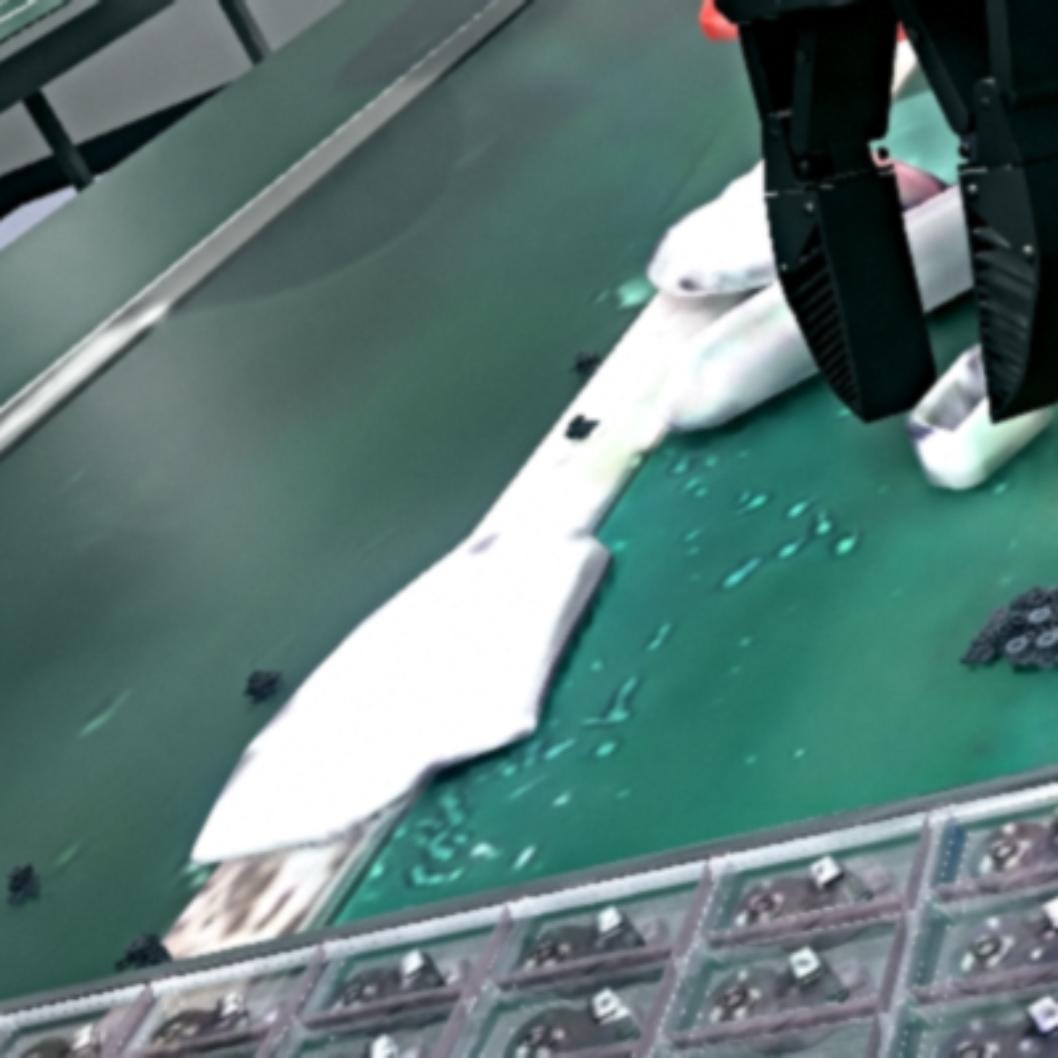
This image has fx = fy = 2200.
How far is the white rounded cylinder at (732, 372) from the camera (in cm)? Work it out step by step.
Real span ≈ 2.8 cm
Opposite edges: (708, 328), (751, 407)
Span in pixels = sqrt((751 - 708)^2 + (407 - 328)^2) = 90 px
Depth = focal length * real span / span in pixels = 2200 * 2.8 / 90 = 68.4 cm
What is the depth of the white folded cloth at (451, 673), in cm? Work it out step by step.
Real span ≈ 13.9 cm
Opposite edges: (206, 864), (610, 550)
Span in pixels = sqrt((610 - 206)^2 + (864 - 550)^2) = 512 px
Depth = focal length * real span / span in pixels = 2200 * 13.9 / 512 = 59.7 cm
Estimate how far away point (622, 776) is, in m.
0.505
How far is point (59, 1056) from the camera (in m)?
0.483
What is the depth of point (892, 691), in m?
0.485
